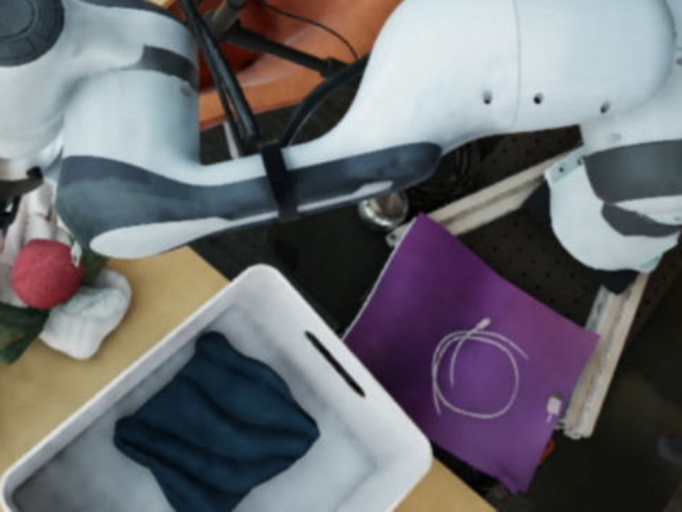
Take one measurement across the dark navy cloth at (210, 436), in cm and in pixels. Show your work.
Real span ≈ 18.7 cm
Endpoints: (160, 487), (275, 371)
Apparent span = √((275 − 160)² + (487 − 371)²) = 163 px
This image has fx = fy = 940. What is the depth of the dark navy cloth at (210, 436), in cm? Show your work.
Depth = focal length × real span / apparent span = 940 × 18.7 / 163 = 107.8 cm
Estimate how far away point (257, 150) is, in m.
2.10
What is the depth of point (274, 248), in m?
1.20
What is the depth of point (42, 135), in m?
0.69
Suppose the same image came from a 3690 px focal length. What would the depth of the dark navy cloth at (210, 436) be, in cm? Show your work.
Depth = focal length × real span / apparent span = 3690 × 18.7 / 163 = 423.3 cm
